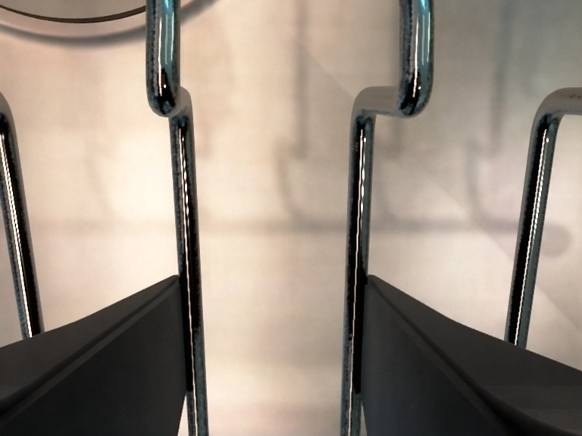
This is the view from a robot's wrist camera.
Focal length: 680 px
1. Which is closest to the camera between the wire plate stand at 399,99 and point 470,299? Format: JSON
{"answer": "wire plate stand at 399,99"}
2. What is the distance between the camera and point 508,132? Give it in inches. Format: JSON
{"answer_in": 7.4}
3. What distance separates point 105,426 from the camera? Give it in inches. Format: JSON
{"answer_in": 2.6}
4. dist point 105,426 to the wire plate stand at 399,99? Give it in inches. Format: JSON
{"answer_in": 1.7}
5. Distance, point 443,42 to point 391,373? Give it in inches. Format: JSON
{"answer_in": 4.8}
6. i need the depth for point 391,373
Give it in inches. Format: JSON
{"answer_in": 3.2}
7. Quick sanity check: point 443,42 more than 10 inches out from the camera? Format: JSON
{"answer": false}
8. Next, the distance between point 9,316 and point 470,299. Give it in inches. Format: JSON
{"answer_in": 5.5}
